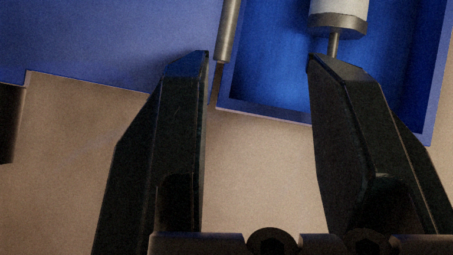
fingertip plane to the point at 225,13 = 1.0 cm
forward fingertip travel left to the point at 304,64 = 2.2 cm
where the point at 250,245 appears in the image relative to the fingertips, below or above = below
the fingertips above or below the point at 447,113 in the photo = above
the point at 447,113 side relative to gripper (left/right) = right
